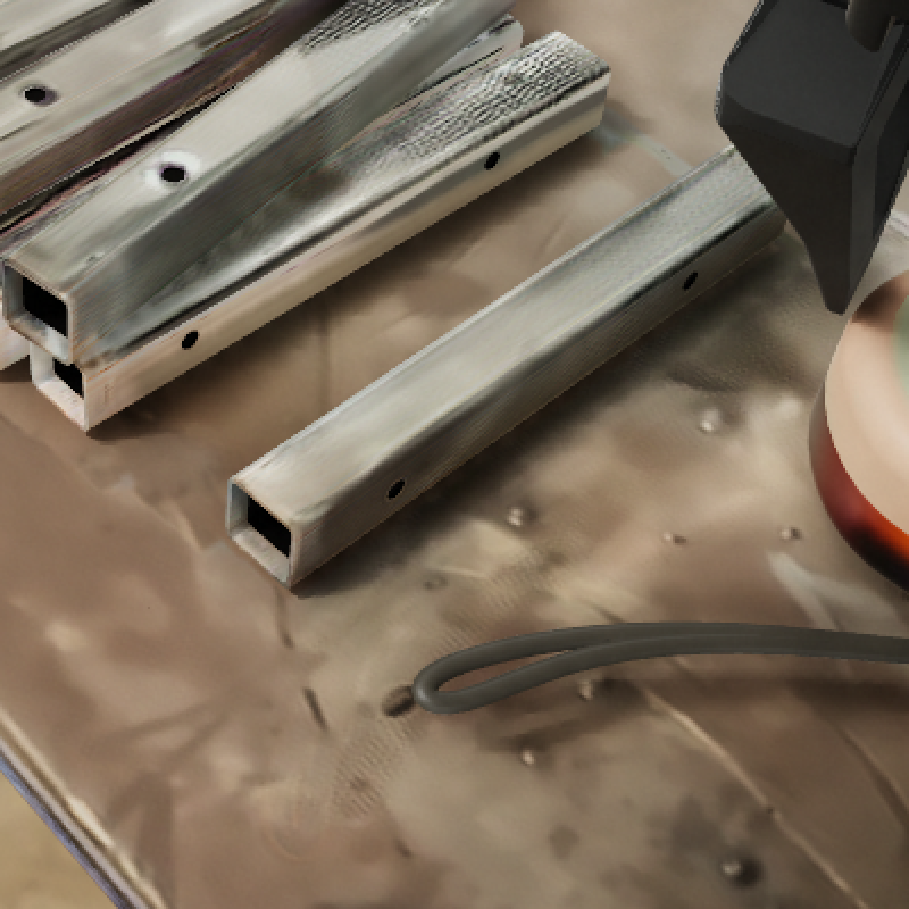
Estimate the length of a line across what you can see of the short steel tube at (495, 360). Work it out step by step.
Physical size ≈ 2.0 cm
Opposite edges: (466, 320), (532, 413)
Size in pixels = √((532 - 466)² + (413 - 320)²) = 114 px
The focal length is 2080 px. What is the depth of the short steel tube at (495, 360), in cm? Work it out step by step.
Depth = focal length · physical size / size in pixels = 2080 · 2.0 / 114 = 36.5 cm
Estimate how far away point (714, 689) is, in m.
0.324
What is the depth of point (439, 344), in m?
0.345
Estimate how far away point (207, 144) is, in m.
0.348
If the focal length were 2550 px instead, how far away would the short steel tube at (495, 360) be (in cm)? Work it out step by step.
Depth = focal length · physical size / size in pixels = 2550 · 2.0 / 114 = 44.7 cm
